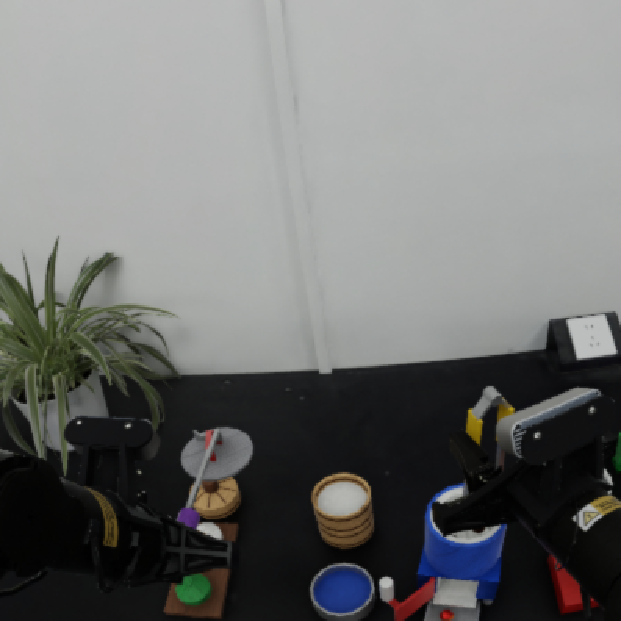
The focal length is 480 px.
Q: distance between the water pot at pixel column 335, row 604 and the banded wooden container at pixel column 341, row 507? Best guess: 12.4 centimeters.
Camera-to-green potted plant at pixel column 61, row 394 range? About 66.4 centimeters.
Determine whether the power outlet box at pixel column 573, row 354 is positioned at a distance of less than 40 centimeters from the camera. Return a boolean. false
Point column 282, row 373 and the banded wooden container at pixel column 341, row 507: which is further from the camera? It would be point column 282, row 373.
